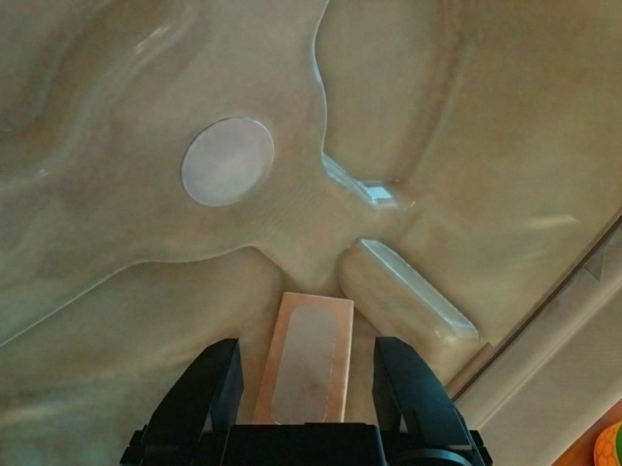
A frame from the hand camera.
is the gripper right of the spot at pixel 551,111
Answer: No
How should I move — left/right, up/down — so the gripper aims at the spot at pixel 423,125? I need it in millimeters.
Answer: 54 mm right and 82 mm up should do it.
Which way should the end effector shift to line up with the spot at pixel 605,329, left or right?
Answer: Easy: right.
